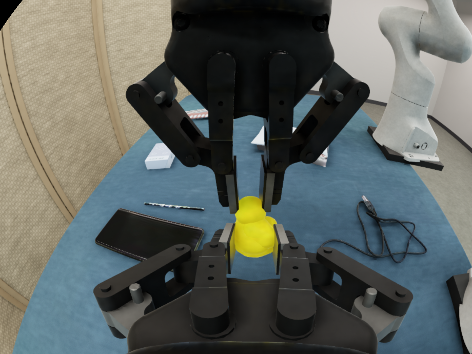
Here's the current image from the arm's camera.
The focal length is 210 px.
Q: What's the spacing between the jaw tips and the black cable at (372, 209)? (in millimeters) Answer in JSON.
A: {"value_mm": 252}
